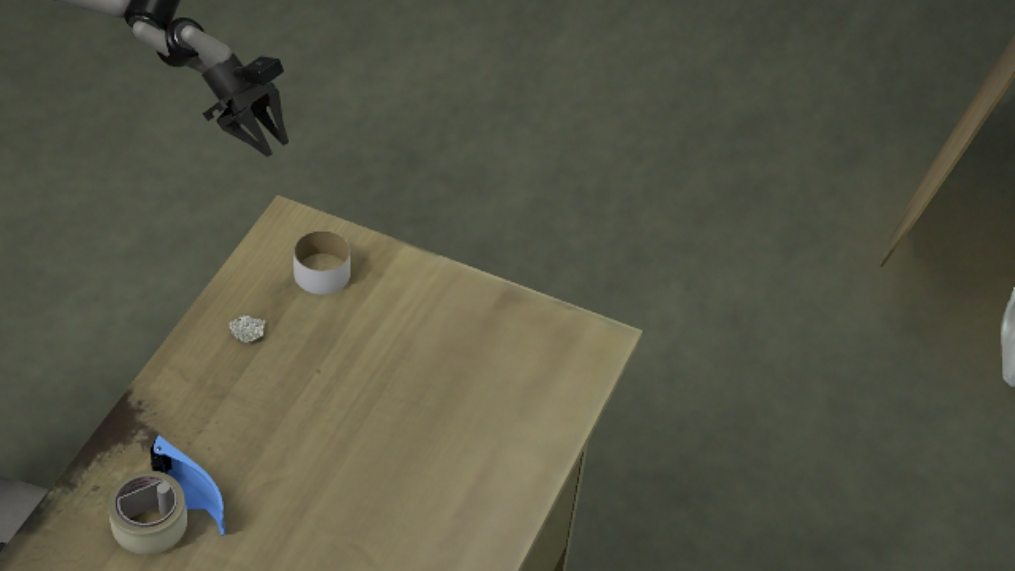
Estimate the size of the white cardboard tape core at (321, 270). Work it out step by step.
Real size ≈ 9.5 cm
Edge pixels: (321, 230), (321, 294)
Size in the image = 294 − 230 = 64 px
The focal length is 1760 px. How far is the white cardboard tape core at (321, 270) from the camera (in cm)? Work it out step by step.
Distance = focal length × real size ÷ size in the image = 1760 × 9.5 ÷ 64 = 261.2 cm
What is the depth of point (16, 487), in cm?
293.6
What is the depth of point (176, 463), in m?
2.244
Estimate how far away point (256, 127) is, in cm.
245.5
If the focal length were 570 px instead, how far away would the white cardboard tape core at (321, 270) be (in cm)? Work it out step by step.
Distance = focal length × real size ÷ size in the image = 570 × 9.5 ÷ 64 = 84.6 cm
